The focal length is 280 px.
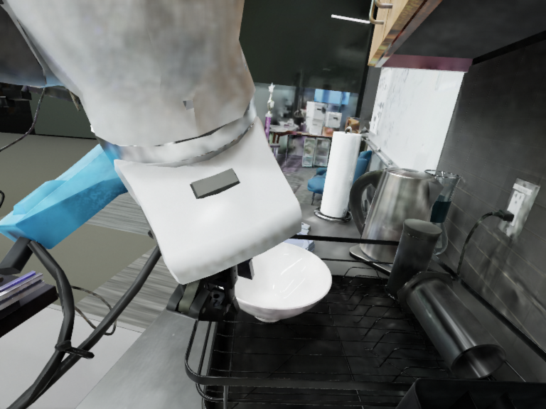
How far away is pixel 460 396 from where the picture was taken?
0.860ft

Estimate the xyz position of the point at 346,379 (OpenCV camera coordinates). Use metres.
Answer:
(0.102, 0.242, 0.384)

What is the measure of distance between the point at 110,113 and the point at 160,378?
38.6 cm

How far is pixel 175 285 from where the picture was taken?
6.247 ft

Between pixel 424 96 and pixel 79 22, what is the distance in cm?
208.2

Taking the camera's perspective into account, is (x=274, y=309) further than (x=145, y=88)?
Yes

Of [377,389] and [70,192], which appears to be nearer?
[70,192]

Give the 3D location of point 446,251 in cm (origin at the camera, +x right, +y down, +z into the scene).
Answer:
(49.8, 13.4, 79.9)

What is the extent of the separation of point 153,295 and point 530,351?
1822 mm

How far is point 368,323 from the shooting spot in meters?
0.488

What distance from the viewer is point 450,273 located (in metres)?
0.469

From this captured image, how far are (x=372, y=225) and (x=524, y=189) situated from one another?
293 millimetres

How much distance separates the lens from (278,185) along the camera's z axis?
130 millimetres

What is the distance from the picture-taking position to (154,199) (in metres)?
0.122

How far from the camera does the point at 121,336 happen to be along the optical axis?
4.819ft

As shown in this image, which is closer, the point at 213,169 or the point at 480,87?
the point at 213,169

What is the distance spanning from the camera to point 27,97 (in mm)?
694
